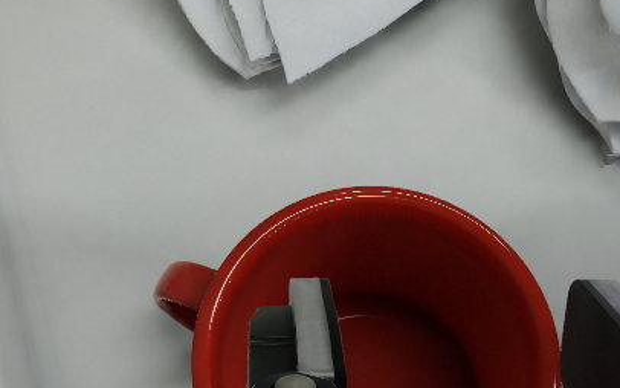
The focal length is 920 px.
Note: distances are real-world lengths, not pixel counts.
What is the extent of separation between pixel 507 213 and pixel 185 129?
0.12 meters

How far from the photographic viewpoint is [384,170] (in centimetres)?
33.5

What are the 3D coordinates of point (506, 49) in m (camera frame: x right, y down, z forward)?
(0.073, -0.054, 0.352)

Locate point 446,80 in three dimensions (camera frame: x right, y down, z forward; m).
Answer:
(0.051, -0.042, 0.348)

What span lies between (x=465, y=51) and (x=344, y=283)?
0.11 meters

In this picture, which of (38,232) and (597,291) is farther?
(38,232)

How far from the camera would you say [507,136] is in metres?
0.34

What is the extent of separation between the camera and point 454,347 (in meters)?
0.30

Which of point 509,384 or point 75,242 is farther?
point 75,242

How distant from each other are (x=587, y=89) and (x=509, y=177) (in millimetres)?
40

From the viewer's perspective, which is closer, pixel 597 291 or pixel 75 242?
pixel 597 291

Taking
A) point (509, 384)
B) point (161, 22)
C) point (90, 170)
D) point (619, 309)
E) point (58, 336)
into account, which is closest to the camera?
point (619, 309)

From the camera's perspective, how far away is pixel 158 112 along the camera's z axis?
1.138 feet

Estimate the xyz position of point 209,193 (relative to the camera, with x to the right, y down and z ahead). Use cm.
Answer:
(-3.6, 0.0, 33.4)

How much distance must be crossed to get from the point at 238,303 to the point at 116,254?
0.10 metres

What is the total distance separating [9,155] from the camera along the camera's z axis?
342 millimetres

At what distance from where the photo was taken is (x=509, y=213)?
32.8cm

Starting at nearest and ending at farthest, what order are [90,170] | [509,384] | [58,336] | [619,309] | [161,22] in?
[619,309] → [509,384] → [58,336] → [90,170] → [161,22]

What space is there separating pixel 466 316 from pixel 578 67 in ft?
0.33

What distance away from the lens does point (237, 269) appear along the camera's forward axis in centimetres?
23.8

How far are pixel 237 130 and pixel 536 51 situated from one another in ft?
0.38

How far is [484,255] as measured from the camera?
0.24 meters

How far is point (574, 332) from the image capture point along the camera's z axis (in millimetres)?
163
